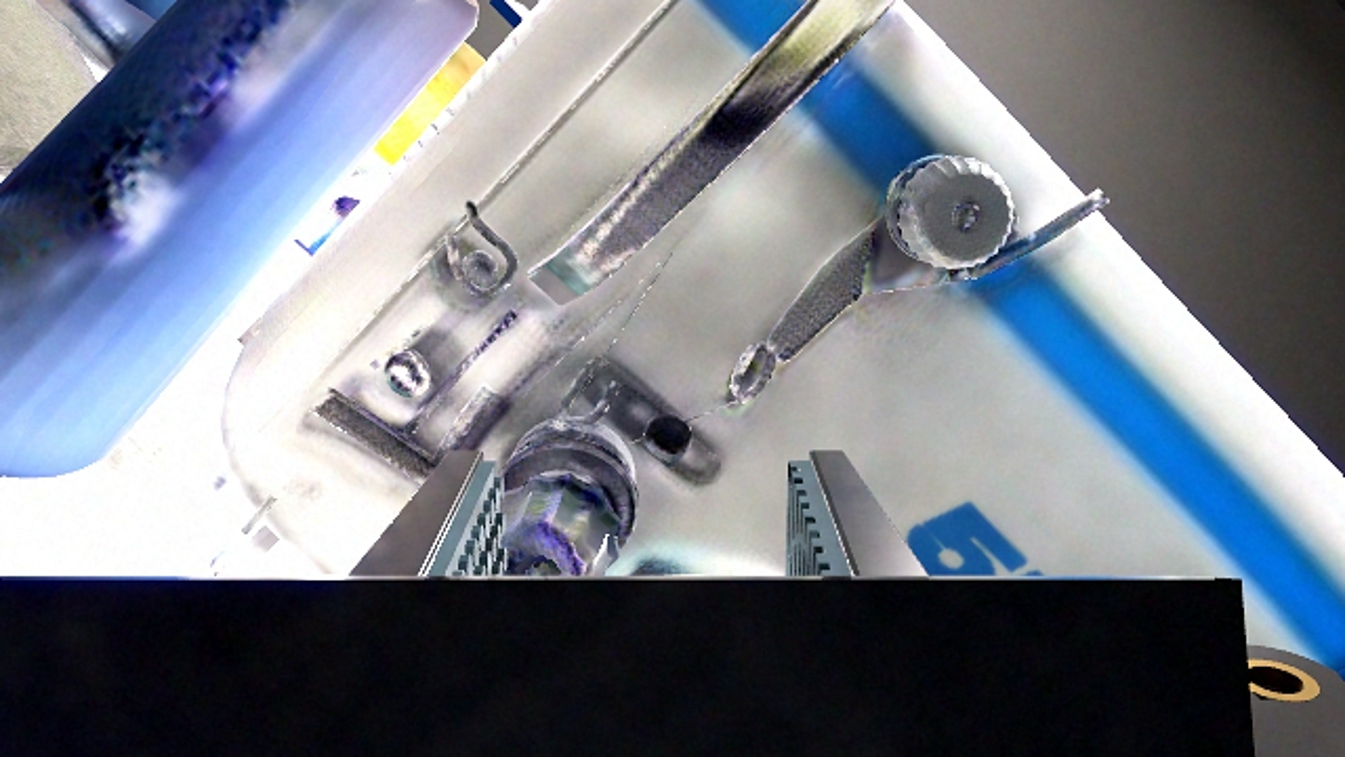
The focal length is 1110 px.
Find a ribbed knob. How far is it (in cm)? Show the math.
Location: (984, 238)
Endpoints: (897, 212), (1012, 212)
Apparent size = 1012 - 897 = 115 px
Physical size ≈ 1.8 cm
Depth = focal length × physical size / apparent size = 1110 × 1.8 / 115 = 17.4 cm
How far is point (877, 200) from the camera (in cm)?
19.6
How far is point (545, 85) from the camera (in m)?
0.197
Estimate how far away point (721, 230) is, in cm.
19.9
